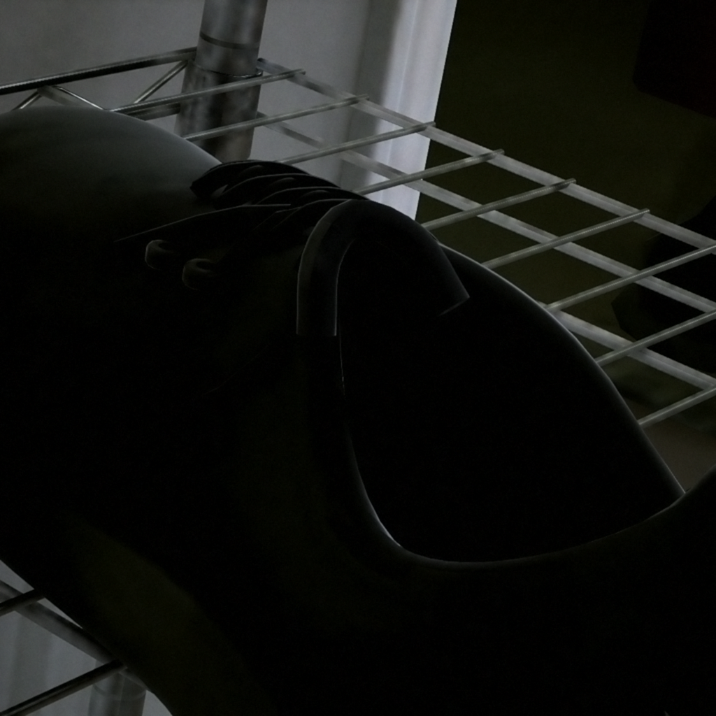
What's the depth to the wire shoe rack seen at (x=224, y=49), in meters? 0.87
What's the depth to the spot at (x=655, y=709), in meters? 0.36
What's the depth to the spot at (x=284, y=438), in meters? 0.45
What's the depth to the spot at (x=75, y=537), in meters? 0.49
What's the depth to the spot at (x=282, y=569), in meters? 0.44
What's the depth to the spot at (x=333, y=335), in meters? 0.44
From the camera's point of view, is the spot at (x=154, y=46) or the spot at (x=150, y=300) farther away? spot at (x=154, y=46)
